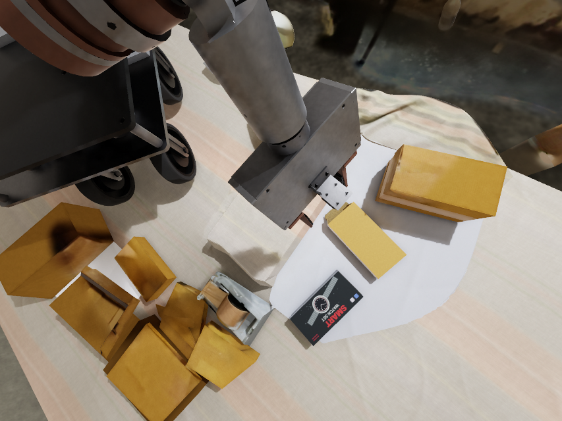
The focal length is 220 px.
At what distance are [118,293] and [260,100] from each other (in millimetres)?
703

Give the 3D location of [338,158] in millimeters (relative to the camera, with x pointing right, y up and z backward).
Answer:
(68, 61, -249)

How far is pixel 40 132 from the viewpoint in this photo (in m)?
0.416

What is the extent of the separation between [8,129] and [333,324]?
2.782 ft

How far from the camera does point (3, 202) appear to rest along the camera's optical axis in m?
0.529

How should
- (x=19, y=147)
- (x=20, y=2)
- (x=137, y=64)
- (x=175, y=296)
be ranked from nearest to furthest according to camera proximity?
(x=20, y=2)
(x=19, y=147)
(x=137, y=64)
(x=175, y=296)

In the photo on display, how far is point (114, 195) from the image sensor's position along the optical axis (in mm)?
732

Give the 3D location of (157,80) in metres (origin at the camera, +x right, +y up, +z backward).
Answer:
(-0.286, 0.305, -0.503)

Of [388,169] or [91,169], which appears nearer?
[91,169]

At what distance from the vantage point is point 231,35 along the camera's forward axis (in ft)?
0.356

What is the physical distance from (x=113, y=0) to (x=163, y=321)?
79.9 centimetres

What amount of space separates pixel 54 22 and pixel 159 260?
0.757m

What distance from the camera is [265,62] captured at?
0.125 meters

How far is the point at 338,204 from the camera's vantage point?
248mm

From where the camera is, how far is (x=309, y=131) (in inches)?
7.83

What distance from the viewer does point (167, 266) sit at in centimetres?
74.4

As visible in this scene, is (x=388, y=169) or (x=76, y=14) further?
(x=388, y=169)
